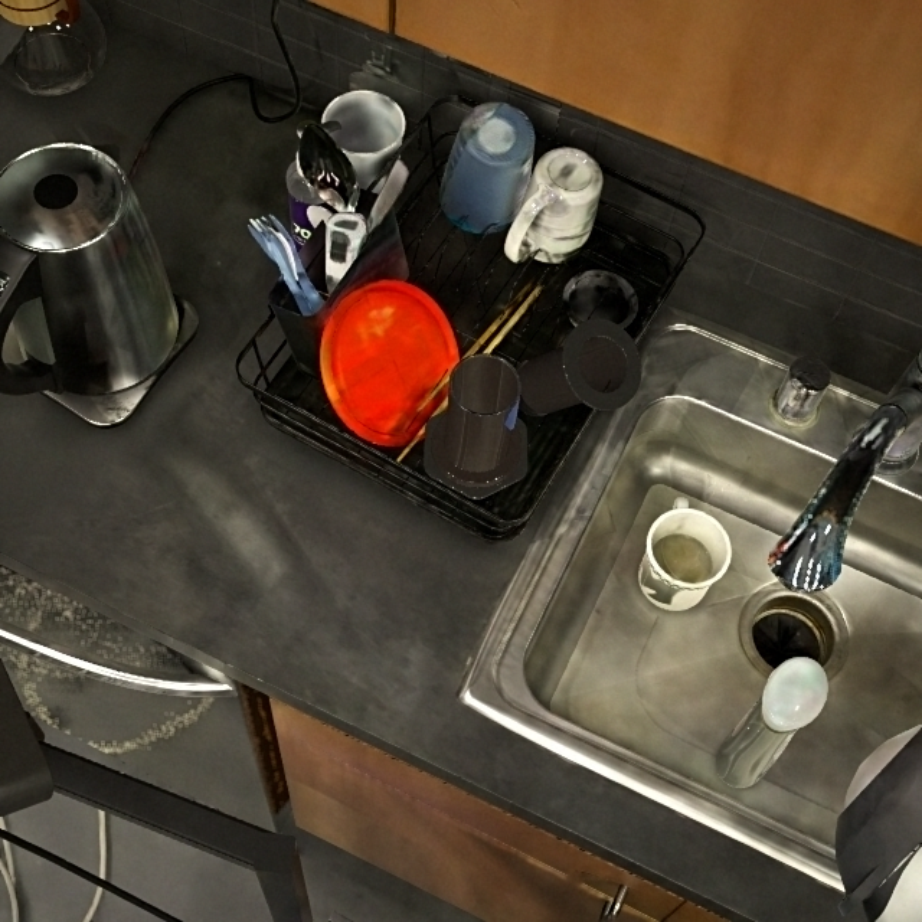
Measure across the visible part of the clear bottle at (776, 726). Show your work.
True size ≈ 4.4 cm
Edges: (753, 706), (790, 739)
Apparent size = √((790 - 753)² + (739 - 706)²) = 50 px
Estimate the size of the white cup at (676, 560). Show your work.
True size ≈ 11.1 cm
Edges: (646, 596), (714, 518)
Apparent size = √((714 - 646)² + (596 - 518)²) = 103 px
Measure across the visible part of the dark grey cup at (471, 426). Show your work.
True size ≈ 9.6 cm
Edges: (425, 426), (525, 426)
Apparent size = 525 - 425 = 100 px
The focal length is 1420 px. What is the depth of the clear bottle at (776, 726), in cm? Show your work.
Distance from the camera = focal length · true size / apparent size = 1420 · 4.4 / 50 = 125.0 cm
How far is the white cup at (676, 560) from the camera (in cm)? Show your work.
Distance from the camera = focal length · true size / apparent size = 1420 · 11.1 / 103 = 153.0 cm
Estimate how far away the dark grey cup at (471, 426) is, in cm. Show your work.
Distance from the camera = focal length · true size / apparent size = 1420 · 9.6 / 100 = 136.3 cm
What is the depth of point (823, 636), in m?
1.52
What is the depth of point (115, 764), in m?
2.11
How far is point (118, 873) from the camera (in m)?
2.04
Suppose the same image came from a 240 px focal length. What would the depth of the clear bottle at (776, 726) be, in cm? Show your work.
Distance from the camera = focal length · true size / apparent size = 240 · 4.4 / 50 = 21.1 cm
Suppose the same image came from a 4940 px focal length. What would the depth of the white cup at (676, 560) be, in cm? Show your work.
Distance from the camera = focal length · true size / apparent size = 4940 · 11.1 / 103 = 532.4 cm
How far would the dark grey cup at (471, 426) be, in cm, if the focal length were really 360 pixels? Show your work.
Distance from the camera = focal length · true size / apparent size = 360 · 9.6 / 100 = 34.6 cm
